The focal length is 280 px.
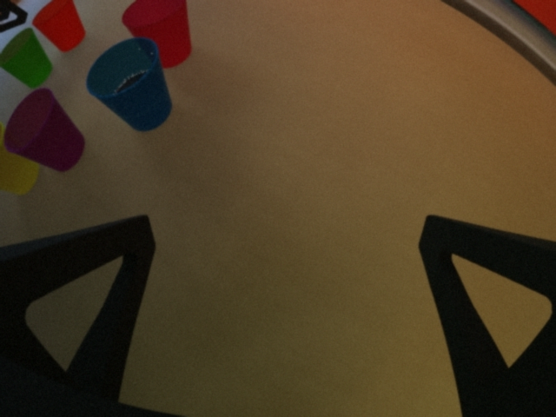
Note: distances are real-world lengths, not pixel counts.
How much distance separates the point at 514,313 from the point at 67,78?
675 millimetres

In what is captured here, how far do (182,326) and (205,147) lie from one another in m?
0.174

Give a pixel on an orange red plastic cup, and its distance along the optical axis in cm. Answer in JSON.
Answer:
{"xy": [66, 22], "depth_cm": 27.6}

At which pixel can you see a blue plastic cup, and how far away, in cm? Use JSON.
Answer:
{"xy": [134, 85], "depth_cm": 19.9}

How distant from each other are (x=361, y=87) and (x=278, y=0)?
20.5 centimetres

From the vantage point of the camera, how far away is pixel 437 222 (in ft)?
0.277

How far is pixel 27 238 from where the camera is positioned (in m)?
0.244

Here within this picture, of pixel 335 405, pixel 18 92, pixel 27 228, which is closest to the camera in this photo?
pixel 335 405

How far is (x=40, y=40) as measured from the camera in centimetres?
34.6

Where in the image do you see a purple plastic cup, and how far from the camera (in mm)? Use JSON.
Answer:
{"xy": [51, 148], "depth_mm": 217}

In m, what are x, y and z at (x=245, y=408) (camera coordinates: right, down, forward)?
(-0.029, 0.180, 0.208)

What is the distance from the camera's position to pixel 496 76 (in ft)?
1.054

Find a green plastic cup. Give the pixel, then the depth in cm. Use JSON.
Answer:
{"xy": [23, 62], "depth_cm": 25.0}

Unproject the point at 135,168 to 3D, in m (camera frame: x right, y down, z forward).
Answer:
(-0.150, -0.042, 0.268)

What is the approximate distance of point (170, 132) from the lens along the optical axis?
11.00 inches

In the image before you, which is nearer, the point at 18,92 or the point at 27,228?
the point at 27,228

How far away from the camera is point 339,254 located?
247 mm

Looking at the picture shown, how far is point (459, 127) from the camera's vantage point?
0.289 m

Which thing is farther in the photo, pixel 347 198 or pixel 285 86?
pixel 285 86

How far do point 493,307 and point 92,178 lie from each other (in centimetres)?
46.3

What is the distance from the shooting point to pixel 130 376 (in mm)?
211
